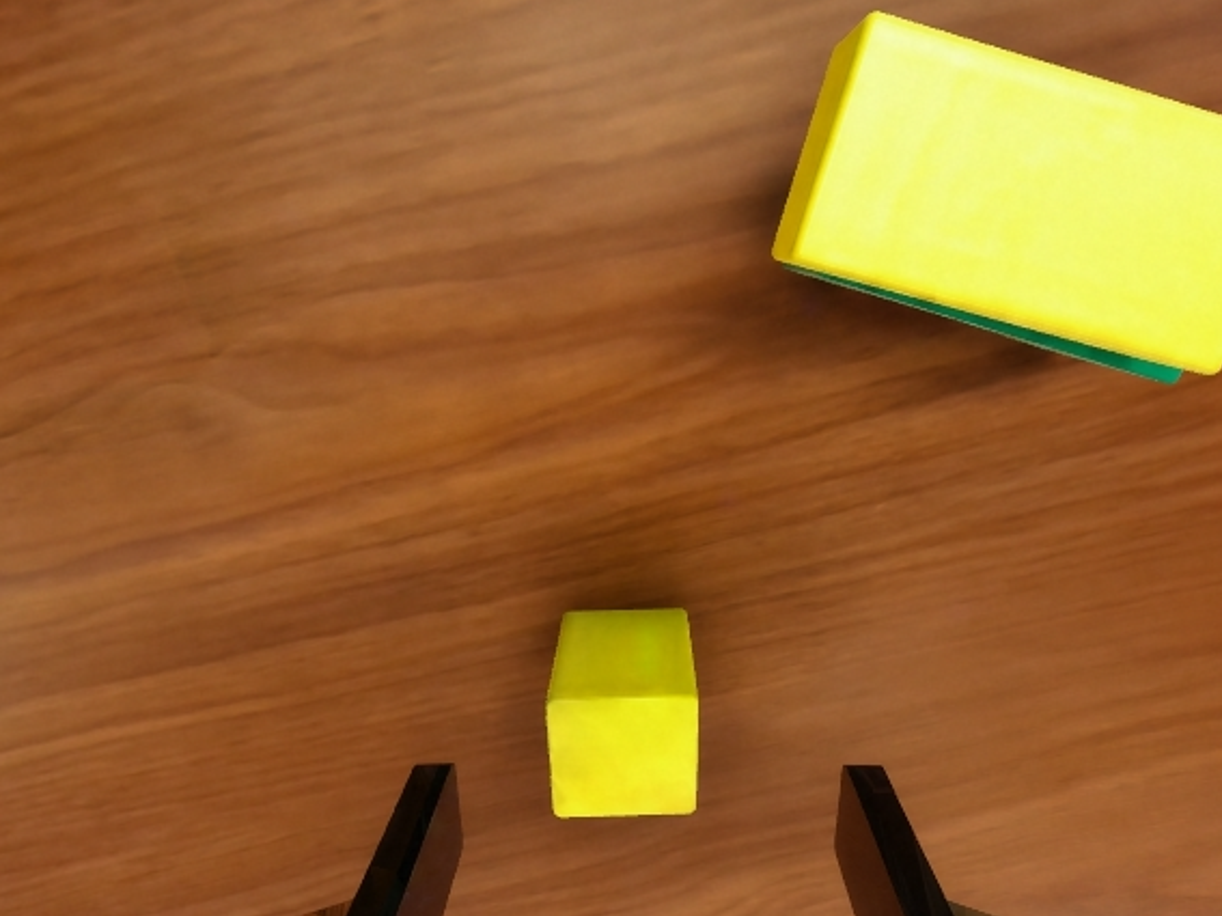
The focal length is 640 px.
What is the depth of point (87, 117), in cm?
11.6
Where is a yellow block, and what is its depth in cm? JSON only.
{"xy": [1175, 238], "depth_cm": 7.9}
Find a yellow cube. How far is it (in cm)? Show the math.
Pixel: (621, 766)
Endpoints: (547, 714), (697, 710)
Size in the image = √((697 − 547)² + (714 − 710)²) = 150 px
Physical size ≈ 2.8 cm
Distance = focal length × physical size / size in the image = 640 × 2.8 / 150 = 11.9 cm
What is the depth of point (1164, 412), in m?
0.133
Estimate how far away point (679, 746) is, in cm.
12.2
